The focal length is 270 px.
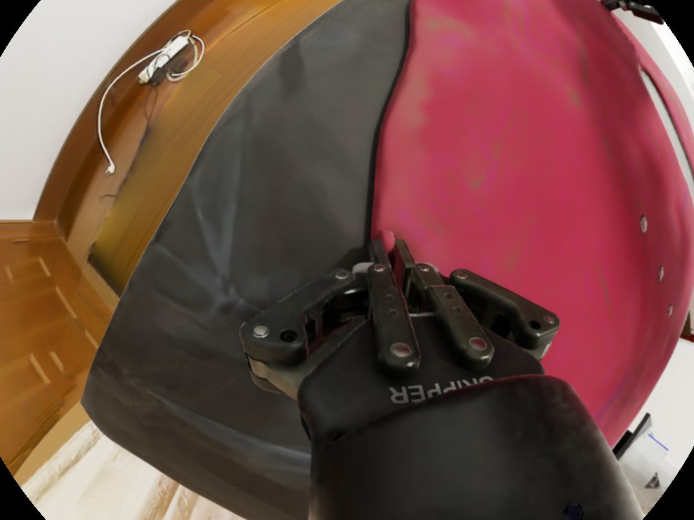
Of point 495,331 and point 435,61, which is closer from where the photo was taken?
point 495,331

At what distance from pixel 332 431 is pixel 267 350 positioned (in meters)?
0.035

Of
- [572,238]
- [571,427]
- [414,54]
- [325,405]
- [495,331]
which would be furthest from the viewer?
[572,238]

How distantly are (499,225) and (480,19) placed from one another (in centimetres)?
19.2

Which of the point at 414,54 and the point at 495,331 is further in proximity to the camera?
the point at 414,54

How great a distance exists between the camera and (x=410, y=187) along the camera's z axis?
170mm

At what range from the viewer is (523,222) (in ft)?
0.578

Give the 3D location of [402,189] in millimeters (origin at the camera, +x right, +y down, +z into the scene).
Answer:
(36, -45, 170)

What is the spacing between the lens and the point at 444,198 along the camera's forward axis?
0.564 ft

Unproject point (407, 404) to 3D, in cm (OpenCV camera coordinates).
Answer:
(1.6, 3.8, 6.5)

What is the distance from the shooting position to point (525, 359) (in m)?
0.075

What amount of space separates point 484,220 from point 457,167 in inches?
1.64

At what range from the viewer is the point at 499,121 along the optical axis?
16.8cm

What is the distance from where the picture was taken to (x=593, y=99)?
0.553 ft

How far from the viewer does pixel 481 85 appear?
0.539ft

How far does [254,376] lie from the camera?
0.300 feet

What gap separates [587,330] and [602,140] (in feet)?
0.638

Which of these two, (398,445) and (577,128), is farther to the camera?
(577,128)

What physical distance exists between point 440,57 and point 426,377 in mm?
213

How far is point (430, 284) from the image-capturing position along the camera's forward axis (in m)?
0.114

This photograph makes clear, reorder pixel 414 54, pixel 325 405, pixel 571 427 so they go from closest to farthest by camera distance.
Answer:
pixel 571 427 < pixel 325 405 < pixel 414 54

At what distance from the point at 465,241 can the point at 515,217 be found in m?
0.048

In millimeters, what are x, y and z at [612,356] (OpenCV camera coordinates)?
(312, 115, 200)
